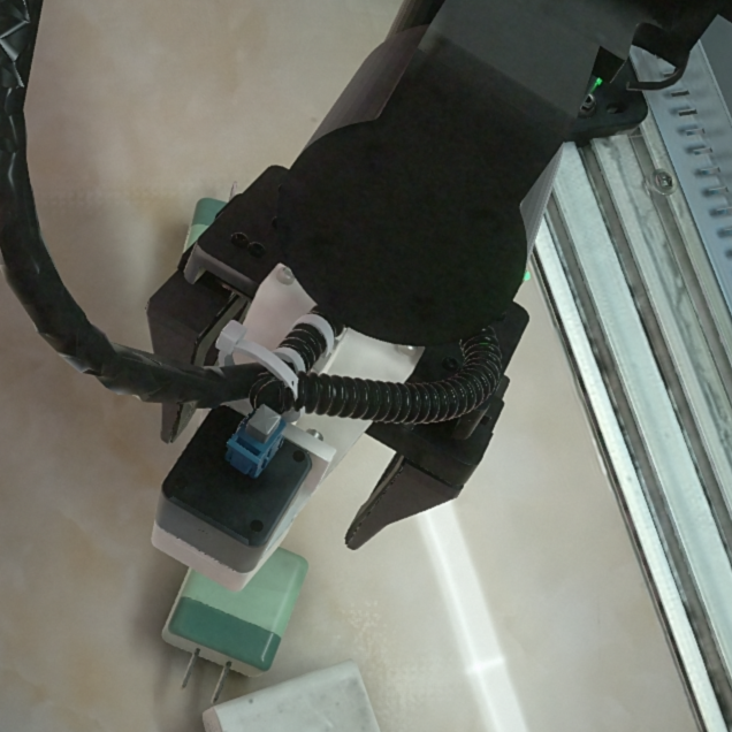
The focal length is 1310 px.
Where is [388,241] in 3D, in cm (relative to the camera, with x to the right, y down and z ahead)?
(0.5, -2.8, 29.1)

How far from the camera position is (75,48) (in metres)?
0.574

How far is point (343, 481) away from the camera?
0.541 meters

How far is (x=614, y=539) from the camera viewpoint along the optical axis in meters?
0.567

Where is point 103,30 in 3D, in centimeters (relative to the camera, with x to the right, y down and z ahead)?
(-11.6, -14.8, 58.1)

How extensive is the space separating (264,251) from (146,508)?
0.155 metres

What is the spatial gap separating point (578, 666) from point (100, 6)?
1.163ft

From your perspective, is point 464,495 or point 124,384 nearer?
point 124,384

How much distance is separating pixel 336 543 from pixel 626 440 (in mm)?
150

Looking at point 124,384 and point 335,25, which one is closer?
point 124,384

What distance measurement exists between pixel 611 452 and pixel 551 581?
0.067m

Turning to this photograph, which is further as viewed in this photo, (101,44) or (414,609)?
(101,44)

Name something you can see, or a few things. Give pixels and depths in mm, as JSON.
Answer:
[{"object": "green plug", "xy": [244, 616], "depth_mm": 484}]

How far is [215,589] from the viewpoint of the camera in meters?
0.484

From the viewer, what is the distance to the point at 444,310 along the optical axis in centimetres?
29.8

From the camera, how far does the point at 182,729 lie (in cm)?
49.1

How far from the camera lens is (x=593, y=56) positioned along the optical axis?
0.977 feet

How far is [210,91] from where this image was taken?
0.586 metres
